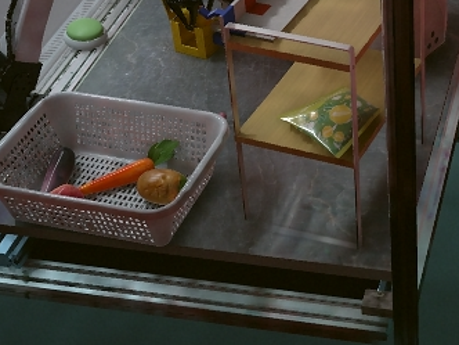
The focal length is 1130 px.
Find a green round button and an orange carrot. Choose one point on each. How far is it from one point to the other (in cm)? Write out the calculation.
Green round button: pixel (78, 33), depth ≈ 225.9 cm
Orange carrot: pixel (155, 160), depth ≈ 191.2 cm
Gap across the image ≈ 31.2 cm
Depth gap = 225.9 − 191.2 = 34.7 cm
Total distance = √(gap across the image² + depth gap²) = √(31.2² + 34.7²) = 46.7 cm
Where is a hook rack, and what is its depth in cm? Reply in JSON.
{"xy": [273, 6], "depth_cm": 170.7}
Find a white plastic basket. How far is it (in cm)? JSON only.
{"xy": [162, 225], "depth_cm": 172.2}
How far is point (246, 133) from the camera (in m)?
1.733
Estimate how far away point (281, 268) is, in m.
1.752
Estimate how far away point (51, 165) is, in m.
1.895
